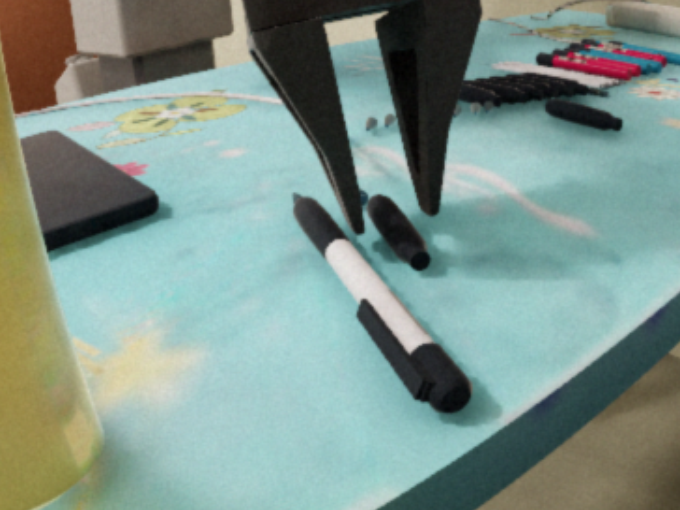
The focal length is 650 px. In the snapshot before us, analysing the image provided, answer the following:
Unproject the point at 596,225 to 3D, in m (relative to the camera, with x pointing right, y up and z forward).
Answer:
(0.099, 0.010, 0.236)

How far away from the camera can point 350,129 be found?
36.6 centimetres

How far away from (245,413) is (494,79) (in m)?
0.32

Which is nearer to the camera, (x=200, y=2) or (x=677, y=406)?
(x=200, y=2)

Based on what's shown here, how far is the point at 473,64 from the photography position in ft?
1.68

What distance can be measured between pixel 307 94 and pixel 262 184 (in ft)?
0.38

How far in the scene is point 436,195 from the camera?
222 millimetres

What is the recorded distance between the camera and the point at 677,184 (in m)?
0.27

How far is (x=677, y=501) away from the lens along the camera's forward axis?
895mm

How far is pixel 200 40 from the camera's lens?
0.77m

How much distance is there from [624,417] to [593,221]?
0.99 meters

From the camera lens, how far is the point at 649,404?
1.11m

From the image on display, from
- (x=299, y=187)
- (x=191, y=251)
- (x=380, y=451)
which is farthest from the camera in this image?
(x=299, y=187)

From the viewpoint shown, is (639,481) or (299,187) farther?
(639,481)

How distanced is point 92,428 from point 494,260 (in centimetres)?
14.2

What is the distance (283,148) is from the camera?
343mm

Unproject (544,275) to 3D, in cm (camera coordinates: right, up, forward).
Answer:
(6.7, -0.7, 20.7)
